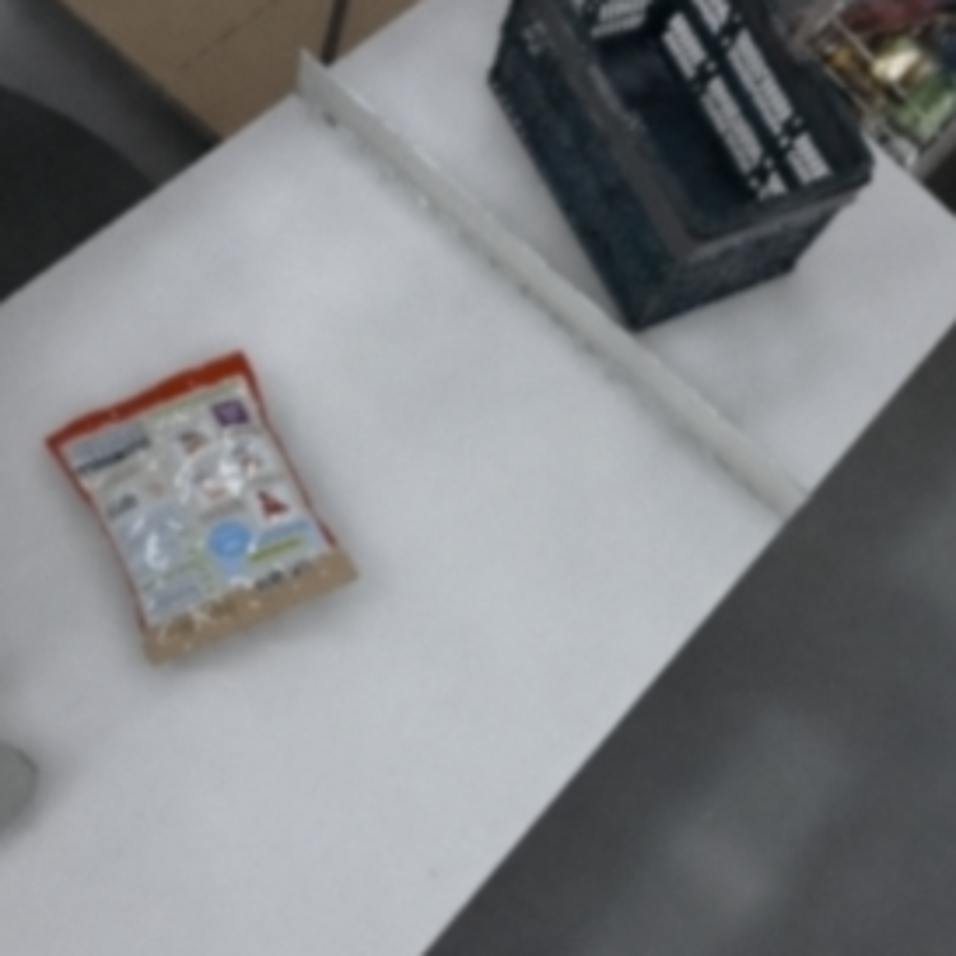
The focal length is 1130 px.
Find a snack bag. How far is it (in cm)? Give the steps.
Position in the image: (197, 478)
Endpoints: (144, 389), (255, 623)
Size in the image = √((255 - 144)² + (623 - 389)²) = 259 px
Actual size ≈ 21.5 cm
Distance = focal length · actual size / size in the image = 1130 · 21.5 / 259 = 93.8 cm
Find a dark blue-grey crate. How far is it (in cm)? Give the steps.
Position in the image: (663, 197)
Endpoints: (541, 178), (791, 35)
Size in the image = √((791 - 541)² + (178 - 35)²) = 288 px
Actual size ≈ 25.2 cm
Distance = focal length · actual size / size in the image = 1130 · 25.2 / 288 = 98.9 cm
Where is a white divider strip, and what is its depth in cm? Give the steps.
Position in the image: (607, 348)
Endpoints: (301, 73), (795, 507)
Size in the image = √((795 - 301)² + (507 - 73)²) = 658 px
Actual size ≈ 59.6 cm
Distance = focal length · actual size / size in the image = 1130 · 59.6 / 658 = 102.4 cm
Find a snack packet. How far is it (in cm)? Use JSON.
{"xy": [908, 5], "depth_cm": 169.9}
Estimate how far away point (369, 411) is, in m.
0.977
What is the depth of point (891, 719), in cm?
188.7
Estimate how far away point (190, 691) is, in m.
0.875
